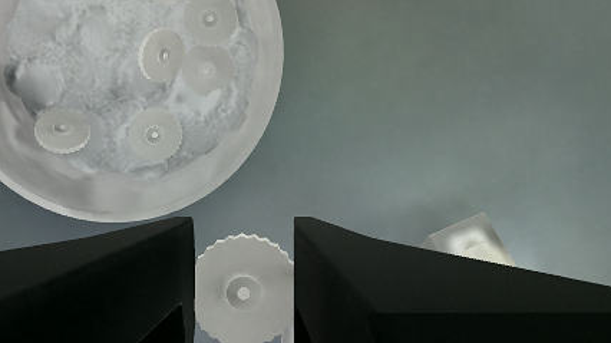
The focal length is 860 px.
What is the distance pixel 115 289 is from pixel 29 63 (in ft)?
0.650

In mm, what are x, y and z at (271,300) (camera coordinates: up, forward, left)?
(-18, 120, 5)

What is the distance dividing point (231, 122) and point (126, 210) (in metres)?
0.042

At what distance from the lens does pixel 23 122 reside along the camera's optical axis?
25.9 centimetres

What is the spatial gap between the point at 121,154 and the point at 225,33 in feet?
0.160

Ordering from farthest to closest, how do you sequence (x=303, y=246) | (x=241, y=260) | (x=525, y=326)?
(x=241, y=260) > (x=303, y=246) > (x=525, y=326)

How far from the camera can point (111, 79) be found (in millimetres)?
251

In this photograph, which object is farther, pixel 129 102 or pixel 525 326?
pixel 129 102

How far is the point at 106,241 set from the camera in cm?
8.1

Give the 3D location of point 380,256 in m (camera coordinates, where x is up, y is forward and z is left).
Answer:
(-0.007, 0.069, -0.006)

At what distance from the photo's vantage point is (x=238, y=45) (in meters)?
0.250

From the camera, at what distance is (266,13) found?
233mm

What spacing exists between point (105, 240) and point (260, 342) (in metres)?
0.045

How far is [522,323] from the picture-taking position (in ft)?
0.141

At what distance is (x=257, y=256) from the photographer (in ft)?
0.392

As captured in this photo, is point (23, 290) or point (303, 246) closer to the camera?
point (23, 290)

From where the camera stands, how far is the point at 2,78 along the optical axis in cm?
25.6
